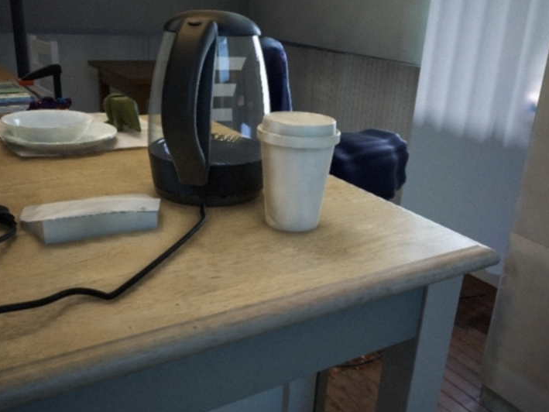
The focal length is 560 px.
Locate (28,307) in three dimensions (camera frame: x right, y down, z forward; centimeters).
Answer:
(-18.1, 7.4, 41.4)

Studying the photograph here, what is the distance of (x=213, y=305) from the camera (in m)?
0.46

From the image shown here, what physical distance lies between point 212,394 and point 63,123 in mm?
609

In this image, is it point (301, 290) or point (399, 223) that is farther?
point (399, 223)

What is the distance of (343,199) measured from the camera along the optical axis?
2.396 feet

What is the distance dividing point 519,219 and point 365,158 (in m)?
0.59

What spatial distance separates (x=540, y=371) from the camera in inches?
59.61

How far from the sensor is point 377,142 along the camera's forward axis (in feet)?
6.56

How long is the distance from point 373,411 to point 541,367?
0.49m

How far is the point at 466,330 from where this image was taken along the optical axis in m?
2.13

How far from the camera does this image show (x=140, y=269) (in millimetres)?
514

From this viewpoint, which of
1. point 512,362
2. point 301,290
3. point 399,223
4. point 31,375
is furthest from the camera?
point 512,362

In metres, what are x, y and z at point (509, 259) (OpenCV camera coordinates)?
(0.655, 0.150, 1.553)

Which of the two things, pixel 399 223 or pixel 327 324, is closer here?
pixel 327 324

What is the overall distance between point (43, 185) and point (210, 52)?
11.25 inches

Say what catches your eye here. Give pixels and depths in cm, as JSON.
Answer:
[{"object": "glass electric kettle", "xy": [190, 159], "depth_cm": 61.0}, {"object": "white plate", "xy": [98, 133], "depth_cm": 93.8}, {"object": "power cord", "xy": [96, 292], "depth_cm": 45.9}, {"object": "white paper cup", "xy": [300, 204], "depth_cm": 60.1}]

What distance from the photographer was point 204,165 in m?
0.63

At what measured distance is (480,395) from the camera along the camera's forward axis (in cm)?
173.1
